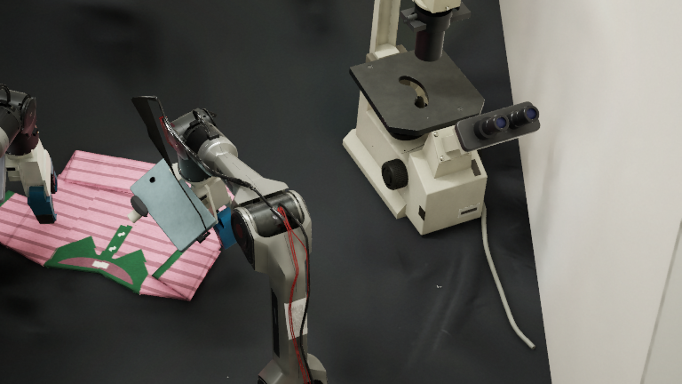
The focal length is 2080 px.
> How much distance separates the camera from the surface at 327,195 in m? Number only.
3.50
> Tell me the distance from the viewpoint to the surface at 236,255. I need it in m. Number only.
3.39
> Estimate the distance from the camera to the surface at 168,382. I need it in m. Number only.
3.18
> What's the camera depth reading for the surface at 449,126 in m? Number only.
3.37
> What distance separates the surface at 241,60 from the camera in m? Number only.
3.75
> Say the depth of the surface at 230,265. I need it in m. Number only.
3.37
